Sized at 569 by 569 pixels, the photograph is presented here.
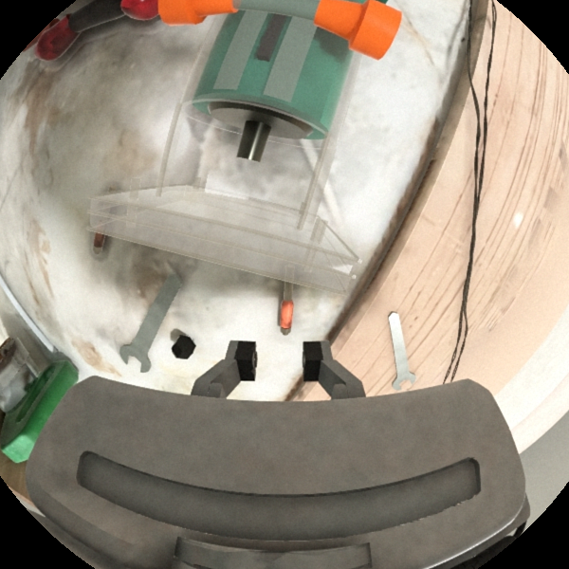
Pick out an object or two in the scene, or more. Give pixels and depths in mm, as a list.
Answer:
- green handheld router (247,75): 52 mm
- small grey wrench (400,347): 175 mm
- dark twisted cord (459,332): 169 mm
- large grey wrench (152,318): 186 mm
- thin white strip (15,303): 192 mm
- small black nut (180,352): 181 mm

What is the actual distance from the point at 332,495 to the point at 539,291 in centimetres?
28.4

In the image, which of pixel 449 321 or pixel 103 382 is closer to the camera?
pixel 103 382

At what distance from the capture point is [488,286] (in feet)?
0.50

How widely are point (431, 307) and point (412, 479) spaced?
13.8cm

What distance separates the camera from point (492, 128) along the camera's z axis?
94mm

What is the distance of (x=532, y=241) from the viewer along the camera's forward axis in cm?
13.0

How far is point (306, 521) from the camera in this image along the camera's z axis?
4.5cm

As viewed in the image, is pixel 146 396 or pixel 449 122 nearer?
pixel 146 396

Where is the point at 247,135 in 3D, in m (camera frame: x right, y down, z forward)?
(-0.015, -0.062, 0.085)

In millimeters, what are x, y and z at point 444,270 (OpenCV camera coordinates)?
(115, -9, 146)

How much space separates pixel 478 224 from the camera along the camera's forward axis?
0.13 metres

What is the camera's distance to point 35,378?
7.70 inches

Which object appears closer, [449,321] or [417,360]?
[449,321]

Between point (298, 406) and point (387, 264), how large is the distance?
114 millimetres

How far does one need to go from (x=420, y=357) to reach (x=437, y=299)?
6.3cm

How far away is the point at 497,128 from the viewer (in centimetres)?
9.4

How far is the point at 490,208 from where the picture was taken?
122mm
